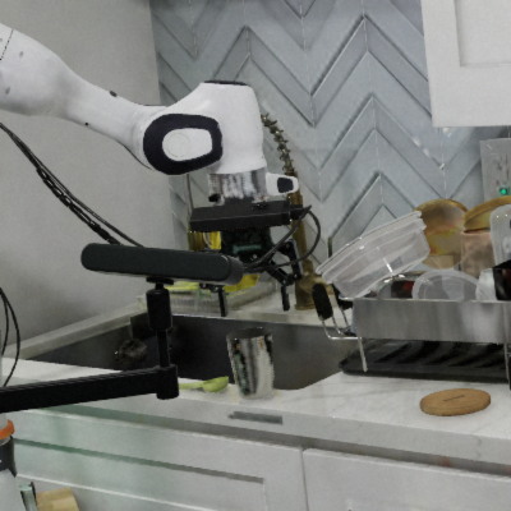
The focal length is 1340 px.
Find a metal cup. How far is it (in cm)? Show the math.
Position in the image: (254, 371)
Edges: (248, 328), (257, 399)
Size in pixels = sqrt((257 - 248)**2 + (399 - 328)**2) = 72 px
Actual size ~ 11.4 cm
Depth = focal length * actual size / size in pixels = 1340 * 11.4 / 72 = 212.2 cm
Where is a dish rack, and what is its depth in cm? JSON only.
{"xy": [433, 327], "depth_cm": 197.1}
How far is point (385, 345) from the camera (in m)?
2.219
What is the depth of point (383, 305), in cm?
200.5
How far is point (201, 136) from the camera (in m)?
1.864
